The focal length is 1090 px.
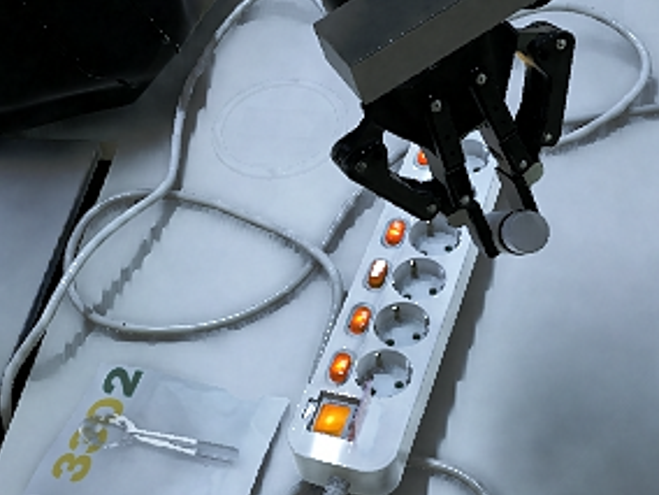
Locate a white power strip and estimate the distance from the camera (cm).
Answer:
[381, 405], 70.1 cm

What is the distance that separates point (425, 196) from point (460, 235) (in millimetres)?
251

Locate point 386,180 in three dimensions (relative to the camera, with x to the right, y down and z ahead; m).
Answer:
(0.028, -0.033, 0.544)

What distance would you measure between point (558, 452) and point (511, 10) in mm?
369

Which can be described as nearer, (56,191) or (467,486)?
(467,486)

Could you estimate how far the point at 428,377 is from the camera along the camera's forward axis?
2.381 ft

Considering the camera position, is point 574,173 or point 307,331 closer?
point 307,331

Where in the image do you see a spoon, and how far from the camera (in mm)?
(203,447), 739 mm

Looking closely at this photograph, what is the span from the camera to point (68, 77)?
88.3 centimetres

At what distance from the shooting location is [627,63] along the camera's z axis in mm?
940

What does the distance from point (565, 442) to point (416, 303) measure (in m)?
0.14

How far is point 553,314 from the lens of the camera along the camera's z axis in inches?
31.00

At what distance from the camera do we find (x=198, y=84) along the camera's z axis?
99.4cm

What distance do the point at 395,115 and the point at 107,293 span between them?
0.39 meters

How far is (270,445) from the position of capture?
749mm

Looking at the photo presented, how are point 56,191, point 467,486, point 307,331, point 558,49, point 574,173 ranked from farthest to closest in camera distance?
1. point 56,191
2. point 574,173
3. point 307,331
4. point 467,486
5. point 558,49

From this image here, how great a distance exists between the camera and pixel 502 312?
0.80 metres

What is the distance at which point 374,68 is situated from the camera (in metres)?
0.43

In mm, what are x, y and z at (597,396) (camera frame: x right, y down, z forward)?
(183, 102, 741)
